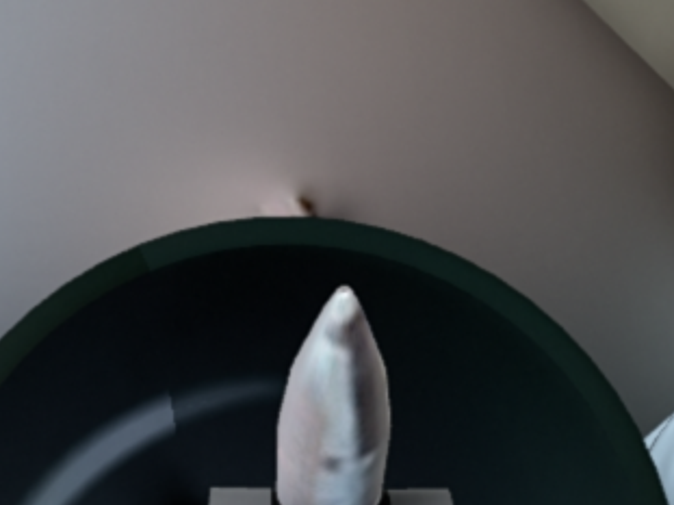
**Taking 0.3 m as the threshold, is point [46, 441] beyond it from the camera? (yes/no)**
no

